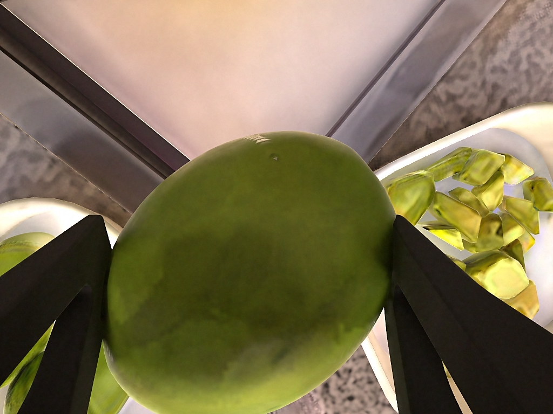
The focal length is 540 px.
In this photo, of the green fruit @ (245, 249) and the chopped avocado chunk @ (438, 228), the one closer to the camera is the green fruit.
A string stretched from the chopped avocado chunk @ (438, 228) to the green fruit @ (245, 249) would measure 179 mm.
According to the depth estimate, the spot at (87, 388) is 106 mm from the camera.
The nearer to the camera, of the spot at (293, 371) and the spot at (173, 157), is the spot at (293, 371).
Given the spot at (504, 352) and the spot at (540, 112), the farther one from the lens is the spot at (540, 112).
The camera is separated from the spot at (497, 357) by 65 mm.
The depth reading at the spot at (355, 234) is 99 mm.
